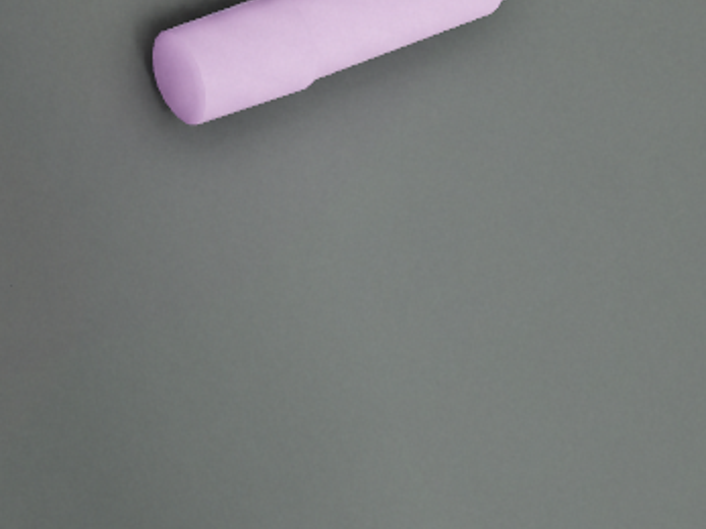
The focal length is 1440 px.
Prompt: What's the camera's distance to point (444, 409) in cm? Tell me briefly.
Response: The distance between the lens and point (444, 409) is 27.6 cm.

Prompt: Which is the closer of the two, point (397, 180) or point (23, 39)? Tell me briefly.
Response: Between point (23, 39) and point (397, 180), the nearer to the camera turns out to be point (23, 39).

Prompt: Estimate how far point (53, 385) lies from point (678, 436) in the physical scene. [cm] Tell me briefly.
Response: A straight line from point (678, 436) to point (53, 385) would be 15.0 cm long.

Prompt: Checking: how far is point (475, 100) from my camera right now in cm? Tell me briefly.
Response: Seen from the camera, point (475, 100) lies at a depth of 29.3 cm.

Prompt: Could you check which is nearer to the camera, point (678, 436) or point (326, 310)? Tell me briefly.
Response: Of the two, point (678, 436) and point (326, 310), the one nearest the camera is point (326, 310).

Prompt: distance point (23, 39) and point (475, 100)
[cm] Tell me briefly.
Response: distance from point (23, 39) to point (475, 100) is roughly 10.0 cm

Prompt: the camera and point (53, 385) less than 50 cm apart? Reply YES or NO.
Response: YES.

